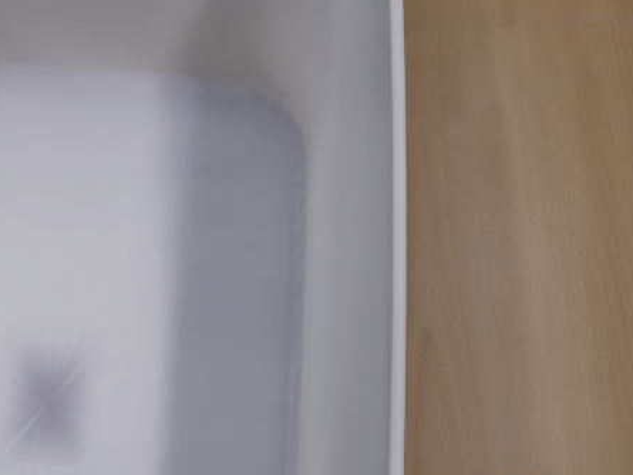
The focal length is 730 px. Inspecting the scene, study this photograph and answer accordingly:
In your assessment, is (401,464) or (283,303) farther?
(283,303)

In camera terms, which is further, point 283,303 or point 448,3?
point 448,3

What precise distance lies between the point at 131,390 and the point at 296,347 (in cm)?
5.7

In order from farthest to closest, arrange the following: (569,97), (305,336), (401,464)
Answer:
(569,97)
(305,336)
(401,464)

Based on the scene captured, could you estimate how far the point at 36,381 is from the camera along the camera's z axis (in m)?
0.237

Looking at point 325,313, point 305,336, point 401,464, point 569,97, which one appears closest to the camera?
point 401,464

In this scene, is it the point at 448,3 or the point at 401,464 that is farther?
the point at 448,3

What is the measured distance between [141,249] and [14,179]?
51mm

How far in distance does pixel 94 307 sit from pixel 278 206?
0.073 metres

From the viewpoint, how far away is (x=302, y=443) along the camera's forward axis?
227mm

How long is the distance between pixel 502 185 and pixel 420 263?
0.149 feet

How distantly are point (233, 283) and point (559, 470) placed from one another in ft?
0.430

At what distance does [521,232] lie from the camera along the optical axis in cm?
27.3

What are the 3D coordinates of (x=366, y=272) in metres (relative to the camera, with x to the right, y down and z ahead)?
(0.009, 0.006, 0.133)

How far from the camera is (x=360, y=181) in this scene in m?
0.146

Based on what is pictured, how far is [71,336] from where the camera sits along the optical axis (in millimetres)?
243

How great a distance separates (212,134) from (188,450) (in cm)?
11.3

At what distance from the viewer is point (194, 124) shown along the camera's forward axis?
269mm

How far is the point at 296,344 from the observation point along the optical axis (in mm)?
247

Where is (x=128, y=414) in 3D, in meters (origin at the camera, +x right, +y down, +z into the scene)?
(-0.062, 0.059, 0.236)

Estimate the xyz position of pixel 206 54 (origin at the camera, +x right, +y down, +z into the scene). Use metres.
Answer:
(-0.038, -0.063, 0.258)

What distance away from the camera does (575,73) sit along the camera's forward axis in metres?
0.295

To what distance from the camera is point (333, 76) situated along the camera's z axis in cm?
20.0
